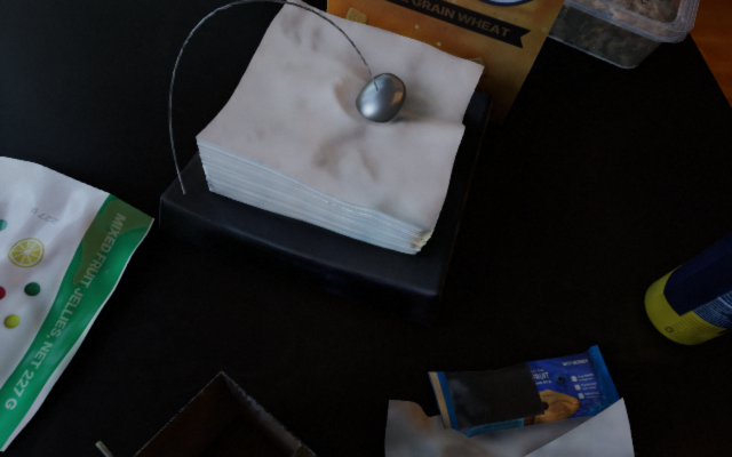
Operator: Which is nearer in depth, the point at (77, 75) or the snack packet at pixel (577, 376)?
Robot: The snack packet at pixel (577, 376).
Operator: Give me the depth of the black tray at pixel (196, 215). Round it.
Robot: About 37 centimetres.
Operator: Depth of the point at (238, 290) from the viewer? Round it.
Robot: About 39 centimetres.
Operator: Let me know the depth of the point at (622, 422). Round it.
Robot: About 33 centimetres.
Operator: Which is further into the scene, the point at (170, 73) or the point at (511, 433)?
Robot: The point at (170, 73).
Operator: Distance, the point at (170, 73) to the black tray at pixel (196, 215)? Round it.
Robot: About 19 centimetres.
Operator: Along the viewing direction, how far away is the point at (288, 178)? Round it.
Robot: About 34 centimetres.
